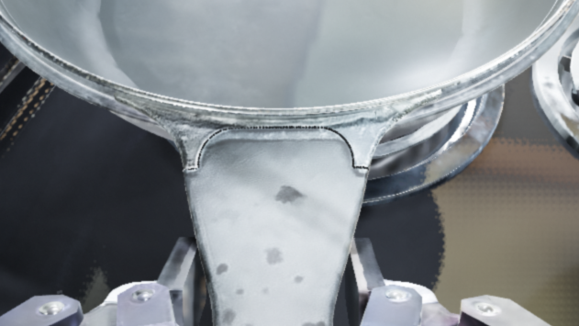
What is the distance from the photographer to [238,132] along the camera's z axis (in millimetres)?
174

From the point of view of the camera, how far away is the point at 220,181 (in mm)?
167

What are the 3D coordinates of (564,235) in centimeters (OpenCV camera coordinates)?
(14.4, 3.8, 29.7)

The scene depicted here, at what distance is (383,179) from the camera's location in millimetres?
309

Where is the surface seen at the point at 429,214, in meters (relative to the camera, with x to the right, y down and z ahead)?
(0.075, 0.027, 0.303)

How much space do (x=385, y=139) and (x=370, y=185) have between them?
0.092m

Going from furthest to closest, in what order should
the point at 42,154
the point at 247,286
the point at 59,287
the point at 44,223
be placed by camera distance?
1. the point at 42,154
2. the point at 44,223
3. the point at 59,287
4. the point at 247,286

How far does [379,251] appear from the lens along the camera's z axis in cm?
28.7

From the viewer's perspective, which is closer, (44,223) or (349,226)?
(349,226)

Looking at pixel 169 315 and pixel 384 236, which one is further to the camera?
pixel 384 236

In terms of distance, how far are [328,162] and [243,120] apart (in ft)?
0.097

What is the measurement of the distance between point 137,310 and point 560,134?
300 mm

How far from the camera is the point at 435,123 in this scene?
1.078 ft

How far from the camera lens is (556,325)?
0.870 feet

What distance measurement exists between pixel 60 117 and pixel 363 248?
0.804 feet

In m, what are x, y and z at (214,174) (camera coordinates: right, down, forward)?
(-0.022, 0.004, 0.168)

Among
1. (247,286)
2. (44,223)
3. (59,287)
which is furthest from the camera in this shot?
(44,223)

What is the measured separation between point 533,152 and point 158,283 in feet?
0.867

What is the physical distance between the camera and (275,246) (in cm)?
15.2

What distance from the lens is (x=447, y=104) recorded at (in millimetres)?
184

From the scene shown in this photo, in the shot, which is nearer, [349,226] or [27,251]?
[349,226]

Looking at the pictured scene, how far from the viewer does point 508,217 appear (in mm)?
303

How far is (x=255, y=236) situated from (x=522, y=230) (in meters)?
0.196
